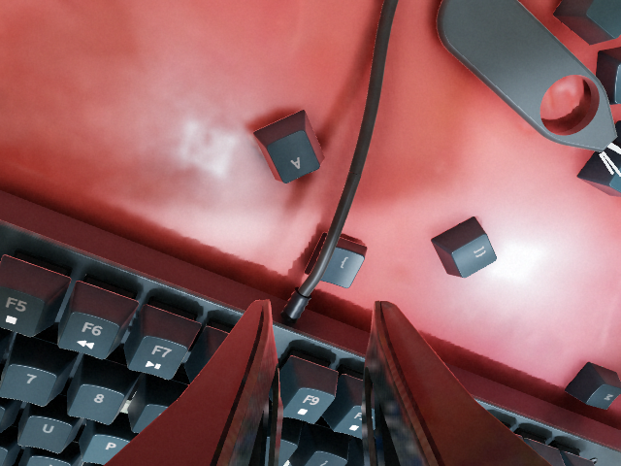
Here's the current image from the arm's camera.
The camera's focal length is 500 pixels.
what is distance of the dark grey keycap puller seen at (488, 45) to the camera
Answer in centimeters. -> About 14.8 cm.
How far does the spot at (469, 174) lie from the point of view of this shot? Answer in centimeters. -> 17.4 cm from the camera.
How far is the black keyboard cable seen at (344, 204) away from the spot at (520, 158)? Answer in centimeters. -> Approximately 6.8 cm.
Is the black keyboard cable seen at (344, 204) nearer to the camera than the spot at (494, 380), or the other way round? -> It looks like the black keyboard cable seen at (344, 204) is nearer.
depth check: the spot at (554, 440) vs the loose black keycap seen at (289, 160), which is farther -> the spot at (554, 440)
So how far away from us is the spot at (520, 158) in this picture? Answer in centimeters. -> I'd estimate 17.4 cm.
